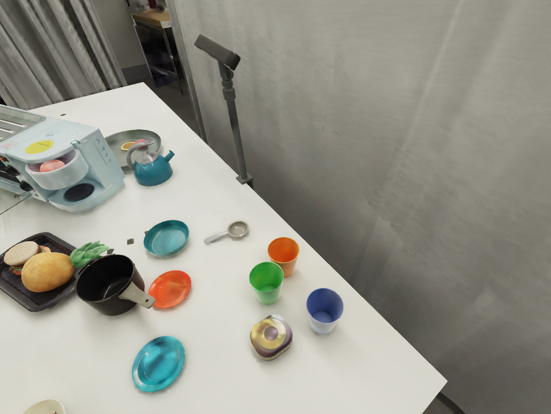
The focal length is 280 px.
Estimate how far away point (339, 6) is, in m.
0.69
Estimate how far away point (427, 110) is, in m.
0.63
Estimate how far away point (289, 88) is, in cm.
99.4
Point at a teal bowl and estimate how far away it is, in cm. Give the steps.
Location: (157, 240)
Opposite edges: (144, 238), (189, 238)
Span in pixels = 189 - 144 = 45 px
Physical span ≈ 12.1 cm
Depth = focal length × physical span / span in pixels = 280 × 12.1 / 45 = 75.3 cm
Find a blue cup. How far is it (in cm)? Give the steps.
Location: (320, 301)
Opposite edges: (320, 287), (331, 330)
Span in pixels = √((331 - 320)² + (330 - 287)²) = 44 px
Physical span ≈ 8.6 cm
Depth = focal length × physical span / span in pixels = 280 × 8.6 / 44 = 54.7 cm
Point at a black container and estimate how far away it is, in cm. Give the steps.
Location: (109, 274)
Opposite edges: (93, 258), (125, 312)
Span in pixels = √((125 - 93)² + (312 - 258)²) = 63 px
Physical span ≈ 14.3 cm
Depth = focal length × physical span / span in pixels = 280 × 14.3 / 63 = 63.6 cm
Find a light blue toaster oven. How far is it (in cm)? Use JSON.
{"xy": [12, 165], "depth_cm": 74.9}
